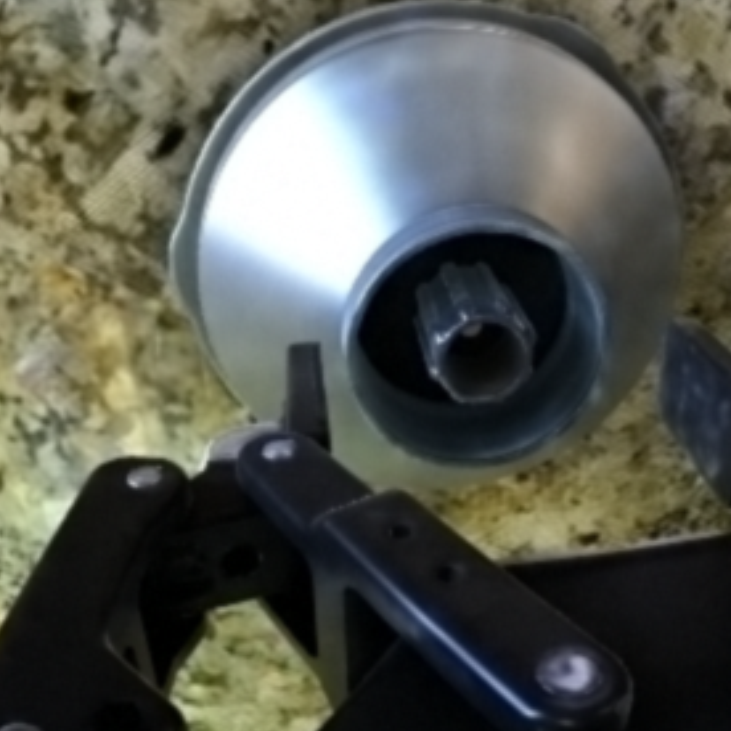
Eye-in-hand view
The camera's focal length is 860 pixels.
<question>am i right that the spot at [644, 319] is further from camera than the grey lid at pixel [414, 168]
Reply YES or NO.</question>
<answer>YES</answer>
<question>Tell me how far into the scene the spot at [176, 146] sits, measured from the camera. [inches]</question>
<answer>around 9.3 inches</answer>
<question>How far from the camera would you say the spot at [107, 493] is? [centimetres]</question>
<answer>around 10.7 centimetres</answer>
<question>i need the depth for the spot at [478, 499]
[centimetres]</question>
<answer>around 29.2 centimetres</answer>
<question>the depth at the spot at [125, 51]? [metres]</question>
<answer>around 0.222 metres</answer>
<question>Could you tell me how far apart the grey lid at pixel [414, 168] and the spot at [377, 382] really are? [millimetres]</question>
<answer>around 50 millimetres</answer>
